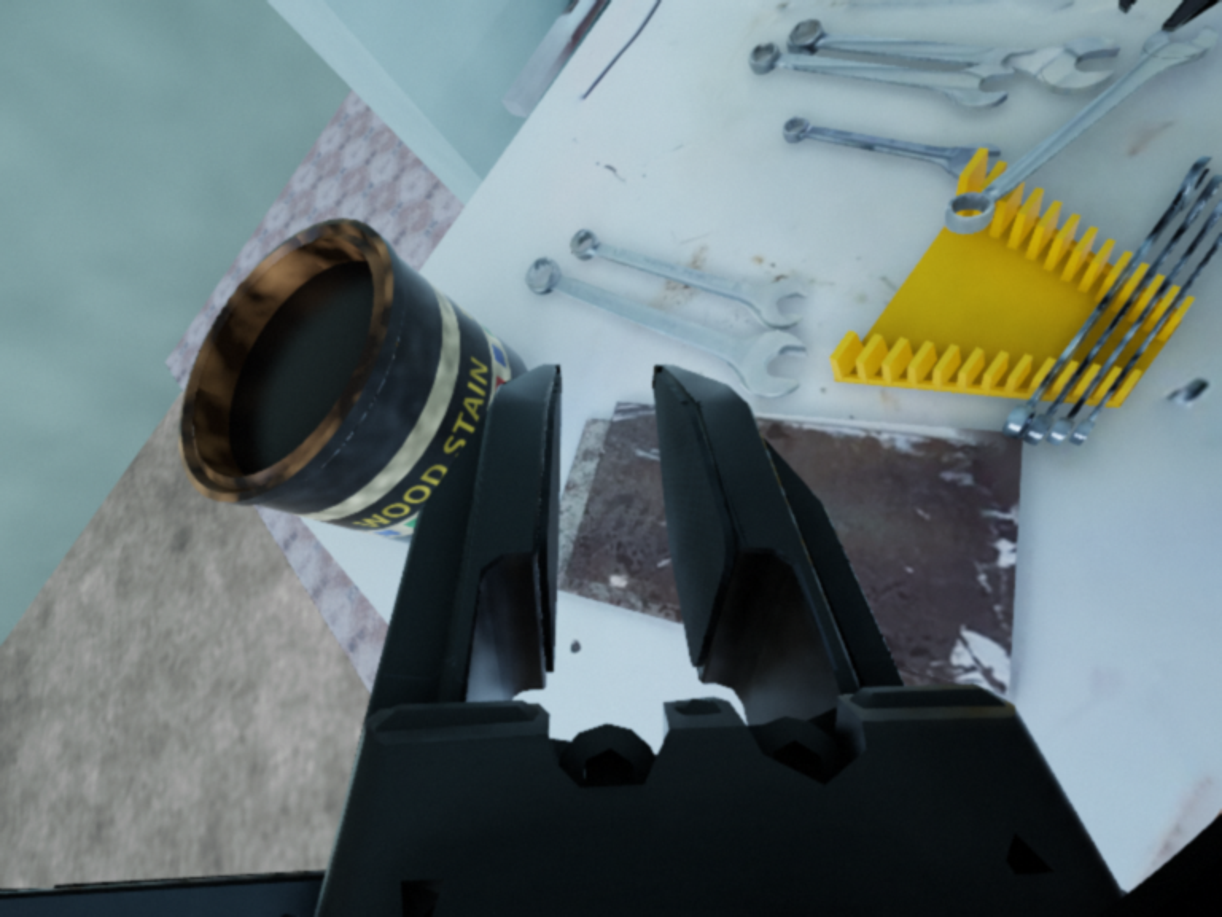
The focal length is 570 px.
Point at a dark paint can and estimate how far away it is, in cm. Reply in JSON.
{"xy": [357, 374], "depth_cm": 25.1}
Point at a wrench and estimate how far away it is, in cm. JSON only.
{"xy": [1050, 64], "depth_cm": 27.3}
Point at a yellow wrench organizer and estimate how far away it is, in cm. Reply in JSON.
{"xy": [968, 285], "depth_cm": 26.1}
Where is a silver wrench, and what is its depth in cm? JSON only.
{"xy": [1157, 51], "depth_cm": 24.9}
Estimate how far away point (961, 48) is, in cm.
29.7
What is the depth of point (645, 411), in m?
0.313
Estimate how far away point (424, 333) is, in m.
0.273
